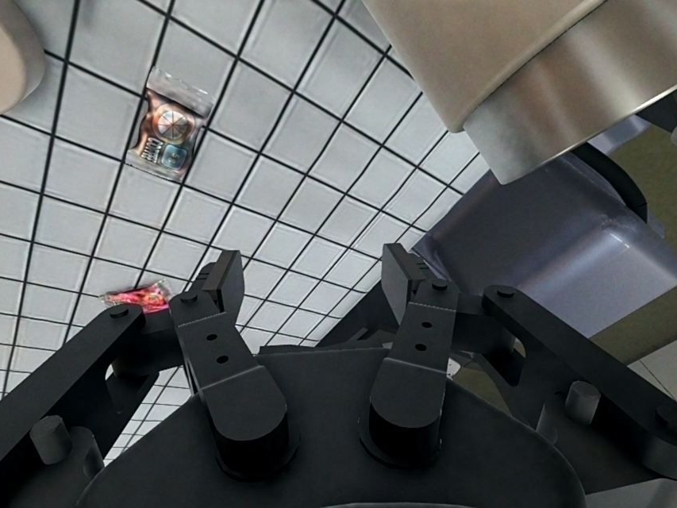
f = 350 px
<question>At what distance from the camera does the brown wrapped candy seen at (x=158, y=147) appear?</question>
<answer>220 mm</answer>
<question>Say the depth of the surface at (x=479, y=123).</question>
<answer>89 mm</answer>
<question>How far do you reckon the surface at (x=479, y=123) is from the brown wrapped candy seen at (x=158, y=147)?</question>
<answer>202 mm</answer>
